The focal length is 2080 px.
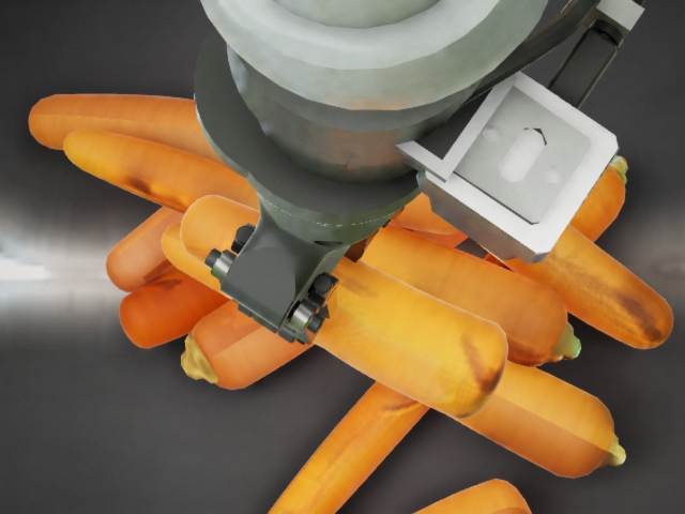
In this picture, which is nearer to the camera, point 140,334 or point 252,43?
point 252,43

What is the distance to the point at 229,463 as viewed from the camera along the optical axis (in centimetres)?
94.4

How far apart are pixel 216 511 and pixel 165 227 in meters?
0.130

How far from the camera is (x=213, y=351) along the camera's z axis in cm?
92.4

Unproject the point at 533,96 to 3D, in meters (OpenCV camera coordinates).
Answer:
(0.052, -0.044, 0.569)

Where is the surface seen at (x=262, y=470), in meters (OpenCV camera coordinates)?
(-0.036, 0.097, 0.943)

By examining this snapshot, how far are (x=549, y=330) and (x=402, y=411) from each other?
7.7 cm

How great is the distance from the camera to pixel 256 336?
0.923m

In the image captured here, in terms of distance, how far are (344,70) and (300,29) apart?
0.045 ft

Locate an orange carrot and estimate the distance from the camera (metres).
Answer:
[389,329], 0.775 metres

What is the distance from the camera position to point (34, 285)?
38.02 inches

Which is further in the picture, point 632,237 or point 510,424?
point 632,237

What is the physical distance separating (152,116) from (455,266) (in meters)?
0.152

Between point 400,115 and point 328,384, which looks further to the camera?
point 328,384

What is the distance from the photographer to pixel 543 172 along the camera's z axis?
561mm

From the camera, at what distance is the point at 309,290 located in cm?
69.5

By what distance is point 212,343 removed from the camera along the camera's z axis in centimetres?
92.4

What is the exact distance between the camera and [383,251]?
90.4 cm
